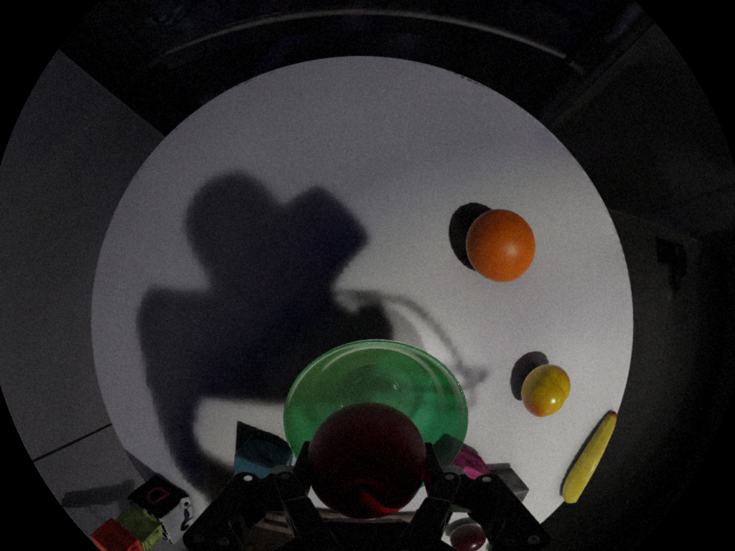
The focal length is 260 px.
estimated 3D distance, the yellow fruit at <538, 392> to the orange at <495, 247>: 16.3 centimetres
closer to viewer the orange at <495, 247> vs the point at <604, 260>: the orange at <495, 247>
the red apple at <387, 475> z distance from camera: 10.4 centimetres
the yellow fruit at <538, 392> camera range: 21.9 centimetres
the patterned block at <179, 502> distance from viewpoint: 22.7 centimetres
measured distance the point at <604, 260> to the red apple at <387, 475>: 39.6 centimetres
